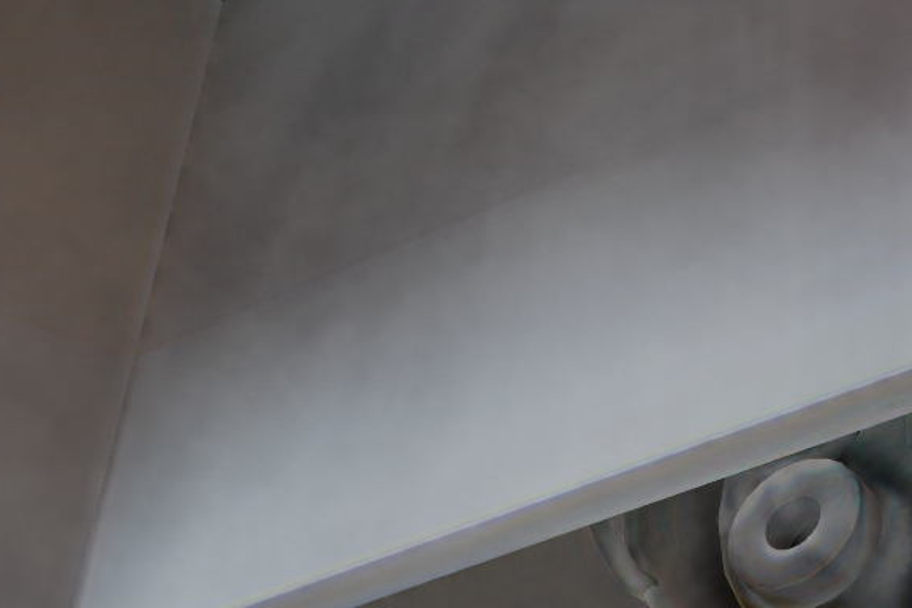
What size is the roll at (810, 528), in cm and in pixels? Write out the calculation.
Real span: about 5.3 cm
Endpoints: (749, 590), (860, 479)
Apparent span = sqrt((860 - 749)^2 + (590 - 479)^2) = 157 px
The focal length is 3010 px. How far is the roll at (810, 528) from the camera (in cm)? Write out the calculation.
Depth = focal length * real span / apparent span = 3010 * 5.3 / 157 = 101.6 cm
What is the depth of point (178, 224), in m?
1.047
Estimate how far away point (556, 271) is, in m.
0.904
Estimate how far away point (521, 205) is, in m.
0.935
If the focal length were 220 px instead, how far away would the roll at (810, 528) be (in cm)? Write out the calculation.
Depth = focal length * real span / apparent span = 220 * 5.3 / 157 = 7.4 cm
